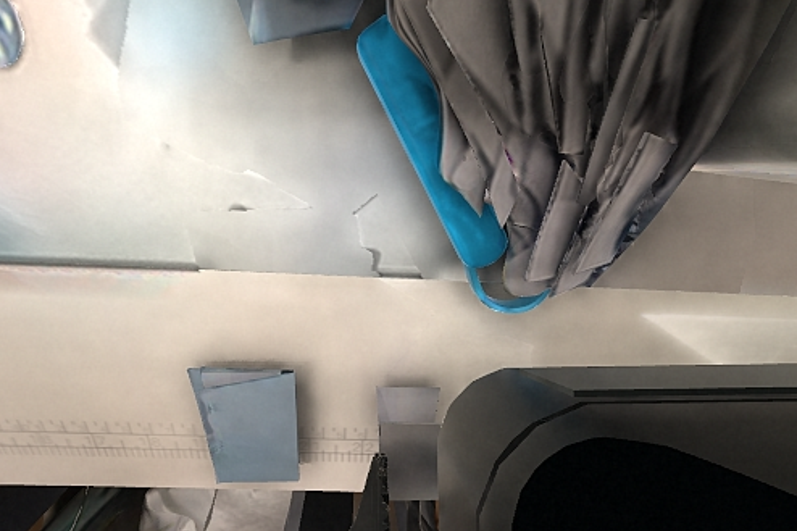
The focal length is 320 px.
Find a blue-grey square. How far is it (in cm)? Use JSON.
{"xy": [237, 446], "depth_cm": 14.0}
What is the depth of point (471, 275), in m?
0.112
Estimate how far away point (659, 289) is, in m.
0.125
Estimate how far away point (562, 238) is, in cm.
9.8
